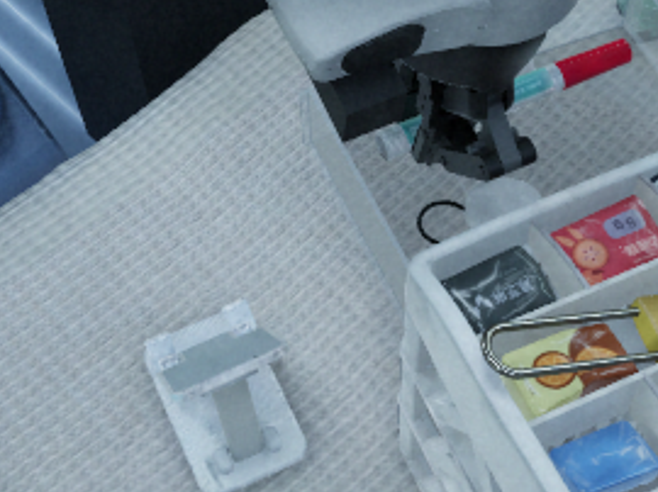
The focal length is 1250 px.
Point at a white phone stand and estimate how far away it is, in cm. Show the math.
Location: (227, 417)
Opposite edges: (172, 423), (275, 379)
Span in pixels = sqrt((275 - 172)^2 + (423 - 379)^2) = 112 px
Physical span ≈ 6.6 cm
Distance from the camera = focal length * physical span / span in pixels = 1250 * 6.6 / 112 = 73.7 cm
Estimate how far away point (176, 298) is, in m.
0.788
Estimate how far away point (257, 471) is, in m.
0.721
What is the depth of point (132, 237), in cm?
81.0
